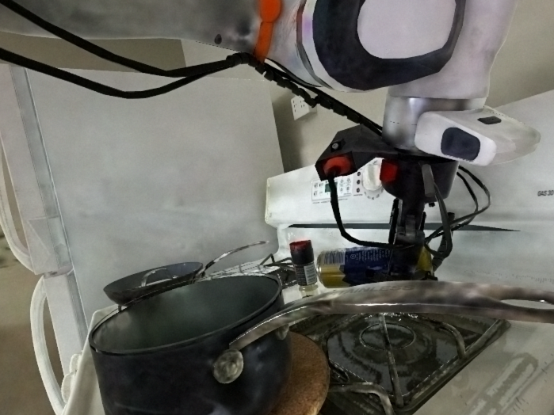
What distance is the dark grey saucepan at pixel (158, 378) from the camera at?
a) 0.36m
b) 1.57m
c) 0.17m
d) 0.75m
c
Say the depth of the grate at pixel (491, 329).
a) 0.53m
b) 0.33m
b
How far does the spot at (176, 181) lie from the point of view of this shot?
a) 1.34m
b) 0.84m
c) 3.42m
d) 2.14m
b
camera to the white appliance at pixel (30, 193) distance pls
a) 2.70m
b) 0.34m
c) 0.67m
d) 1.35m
c
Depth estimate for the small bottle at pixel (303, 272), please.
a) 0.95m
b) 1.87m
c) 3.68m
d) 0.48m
d
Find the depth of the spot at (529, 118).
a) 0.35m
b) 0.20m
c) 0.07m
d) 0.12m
a
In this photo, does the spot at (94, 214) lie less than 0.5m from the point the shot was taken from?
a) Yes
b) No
b
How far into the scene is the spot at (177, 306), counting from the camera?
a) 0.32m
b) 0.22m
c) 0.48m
a
